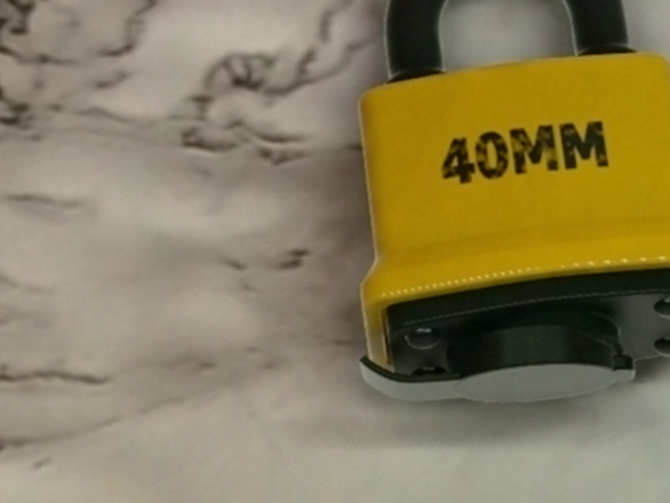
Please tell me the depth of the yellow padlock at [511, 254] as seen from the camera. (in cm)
roughly 55.1 cm

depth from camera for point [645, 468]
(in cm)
roughly 57.2 cm

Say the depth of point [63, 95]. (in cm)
roughly 59.6 cm

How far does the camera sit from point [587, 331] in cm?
roughly 55.4 cm

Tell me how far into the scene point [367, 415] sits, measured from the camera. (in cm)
roughly 57.7 cm

